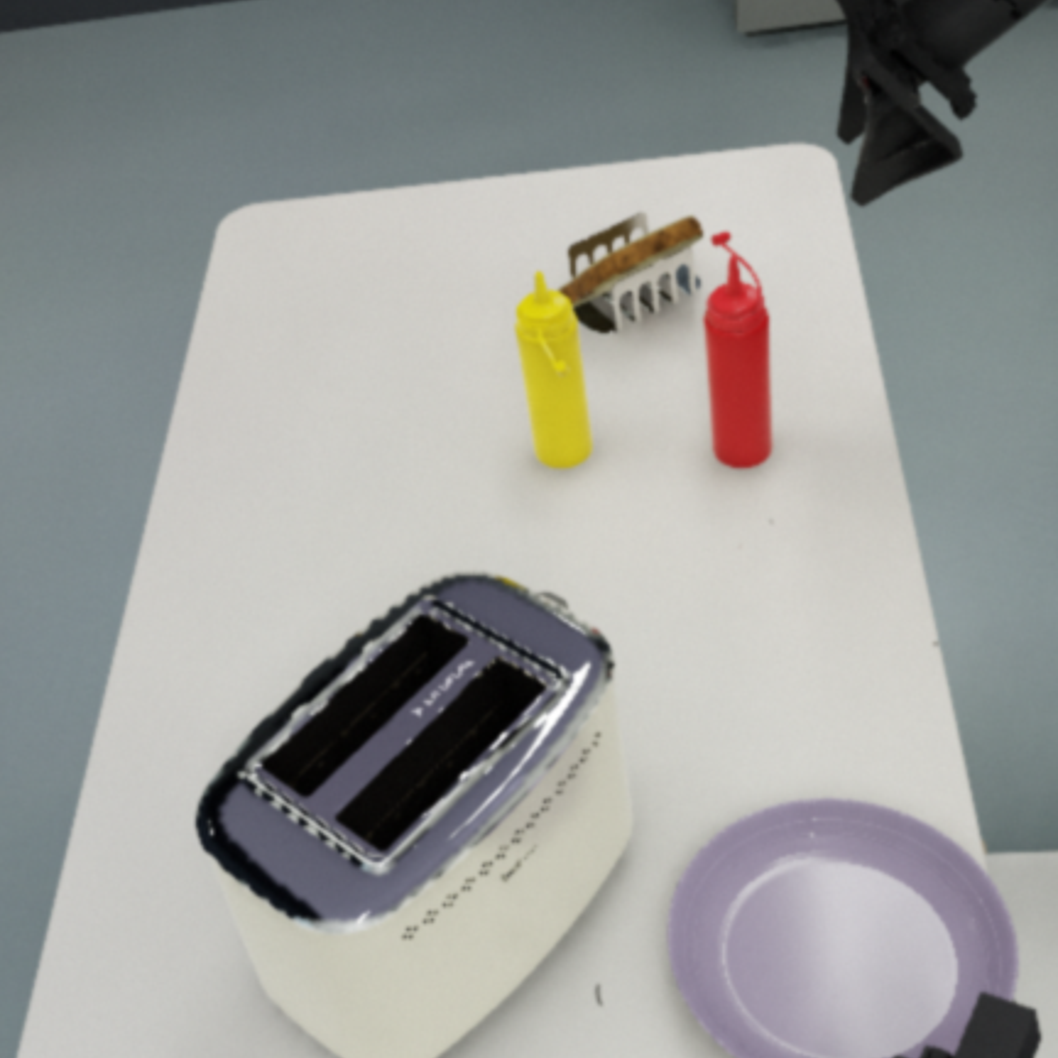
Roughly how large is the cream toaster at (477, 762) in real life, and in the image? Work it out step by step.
Actual size ≈ 28.7 cm
Edge pixels: (259, 981), (604, 636)
Size in the image = √((604 − 259)² + (981 − 636)²) = 488 px
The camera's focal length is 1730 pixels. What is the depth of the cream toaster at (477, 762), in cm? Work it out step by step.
Distance = focal length × actual size / size in the image = 1730 × 28.7 / 488 = 101.7 cm
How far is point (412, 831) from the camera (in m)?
0.933
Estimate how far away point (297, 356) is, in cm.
155.0
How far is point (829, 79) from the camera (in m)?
2.969
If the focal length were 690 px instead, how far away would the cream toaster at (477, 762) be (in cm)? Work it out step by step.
Distance = focal length × actual size / size in the image = 690 × 28.7 / 488 = 40.6 cm
